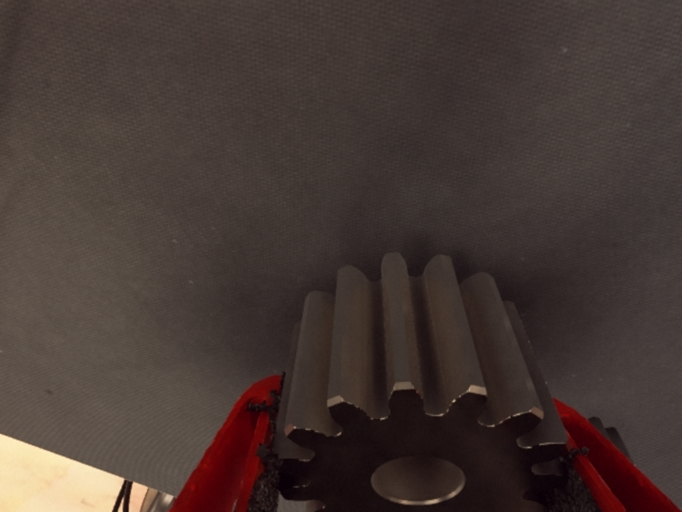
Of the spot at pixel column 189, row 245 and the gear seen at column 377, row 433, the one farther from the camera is the spot at pixel column 189, row 245.
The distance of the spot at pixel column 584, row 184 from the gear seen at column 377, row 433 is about 0.066 meters.
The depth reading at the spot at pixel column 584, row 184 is 0.093 meters.
